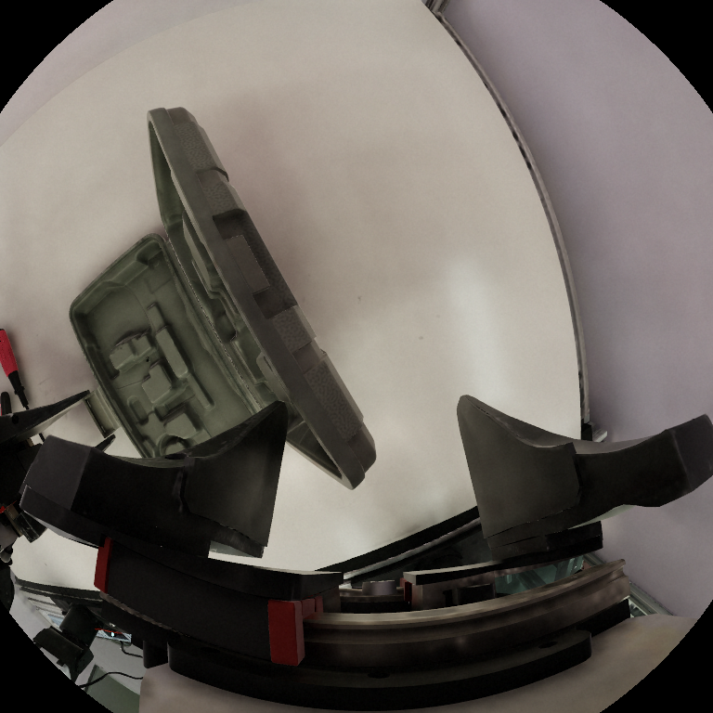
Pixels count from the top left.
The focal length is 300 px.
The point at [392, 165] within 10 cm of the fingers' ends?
no
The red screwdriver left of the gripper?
yes
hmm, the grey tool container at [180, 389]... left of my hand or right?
left
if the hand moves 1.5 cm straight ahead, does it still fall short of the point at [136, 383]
yes
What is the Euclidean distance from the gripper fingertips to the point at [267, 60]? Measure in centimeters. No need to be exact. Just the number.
35
